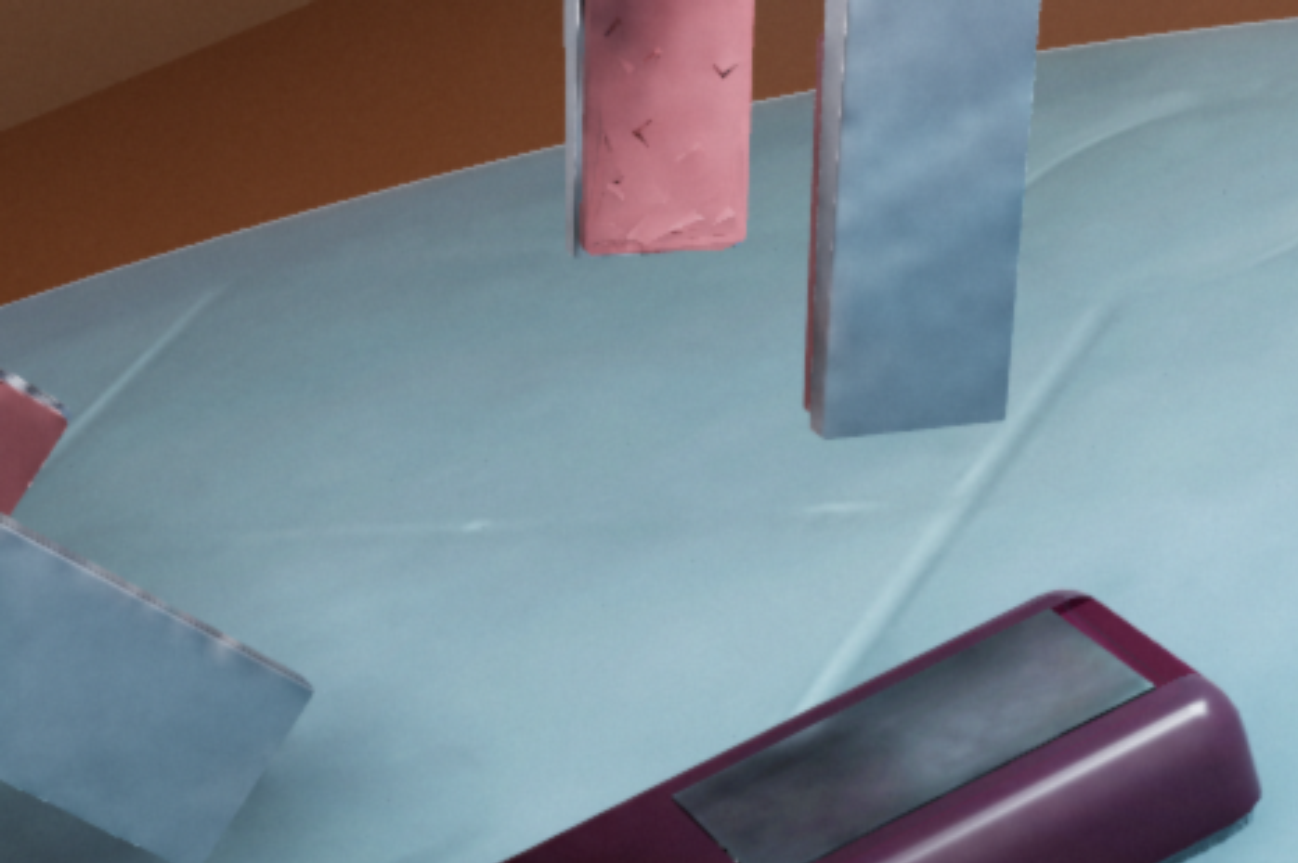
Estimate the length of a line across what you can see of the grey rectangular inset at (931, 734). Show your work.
Actual size: about 5.5 cm
Endpoints: (715, 843), (1105, 648)
Size in pixels = sqrt((1105 - 715)^2 + (843 - 648)^2) = 436 px
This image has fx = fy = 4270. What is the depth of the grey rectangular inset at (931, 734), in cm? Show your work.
Depth = focal length * actual size / size in pixels = 4270 * 5.5 / 436 = 53.9 cm
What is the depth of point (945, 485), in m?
0.62
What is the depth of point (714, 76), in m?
0.52
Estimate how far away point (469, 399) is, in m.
0.70
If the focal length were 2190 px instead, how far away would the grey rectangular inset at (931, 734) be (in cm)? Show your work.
Depth = focal length * actual size / size in pixels = 2190 * 5.5 / 436 = 27.6 cm
